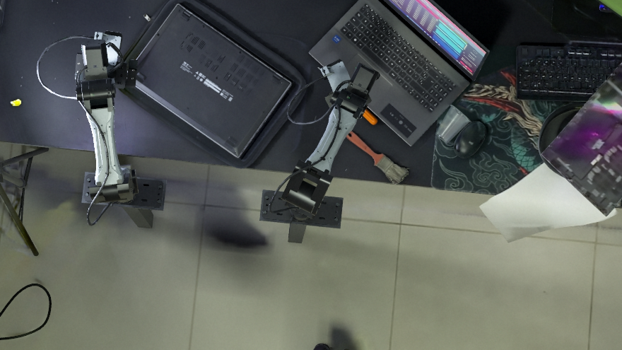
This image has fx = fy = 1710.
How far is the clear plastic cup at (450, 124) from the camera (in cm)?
450.8
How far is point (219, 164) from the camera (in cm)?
444.3
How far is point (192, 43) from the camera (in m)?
4.453
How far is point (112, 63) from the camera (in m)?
4.056
